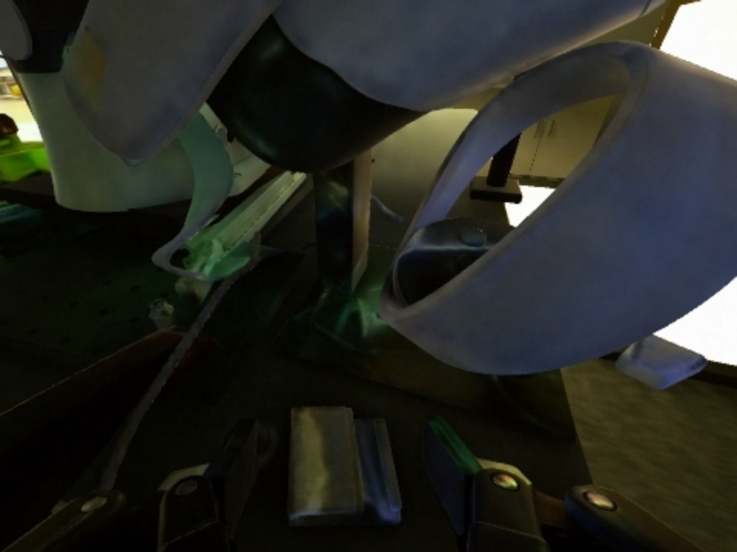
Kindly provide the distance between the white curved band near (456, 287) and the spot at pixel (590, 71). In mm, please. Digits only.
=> 70
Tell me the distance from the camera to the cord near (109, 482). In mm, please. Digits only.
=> 104
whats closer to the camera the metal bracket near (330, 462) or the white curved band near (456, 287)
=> white curved band
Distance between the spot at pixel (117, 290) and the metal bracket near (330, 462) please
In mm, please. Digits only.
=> 188
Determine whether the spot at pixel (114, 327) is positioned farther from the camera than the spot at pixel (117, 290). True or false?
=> False
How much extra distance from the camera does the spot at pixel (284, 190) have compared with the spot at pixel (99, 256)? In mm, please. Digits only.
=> 105
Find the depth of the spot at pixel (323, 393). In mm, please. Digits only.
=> 162
